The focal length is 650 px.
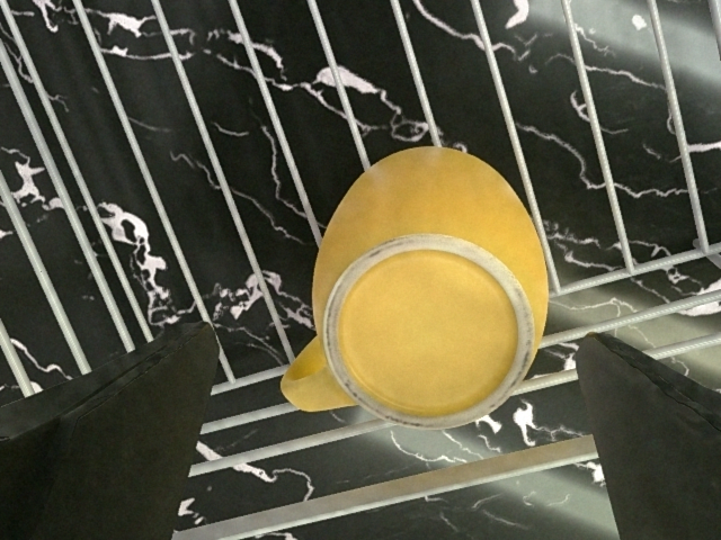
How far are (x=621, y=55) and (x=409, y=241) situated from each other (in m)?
0.16

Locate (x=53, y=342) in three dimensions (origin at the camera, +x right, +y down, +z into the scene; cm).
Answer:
(-15.6, 3.7, 33.3)

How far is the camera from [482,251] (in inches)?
6.55

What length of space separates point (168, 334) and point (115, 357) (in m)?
0.21

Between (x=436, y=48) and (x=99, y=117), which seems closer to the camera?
(x=436, y=48)

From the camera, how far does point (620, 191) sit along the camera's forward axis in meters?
0.28

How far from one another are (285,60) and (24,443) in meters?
0.23

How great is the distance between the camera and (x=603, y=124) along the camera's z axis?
0.28 meters

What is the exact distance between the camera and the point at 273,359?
32.1 cm

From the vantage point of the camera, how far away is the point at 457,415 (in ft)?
0.59

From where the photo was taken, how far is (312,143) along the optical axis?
0.960ft

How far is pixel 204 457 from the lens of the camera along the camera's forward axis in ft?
1.11

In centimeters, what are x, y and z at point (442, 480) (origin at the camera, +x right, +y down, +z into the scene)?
(2.5, 6.4, 19.7)

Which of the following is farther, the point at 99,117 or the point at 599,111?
the point at 99,117

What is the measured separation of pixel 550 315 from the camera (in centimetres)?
29.9

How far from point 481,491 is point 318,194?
0.17 m
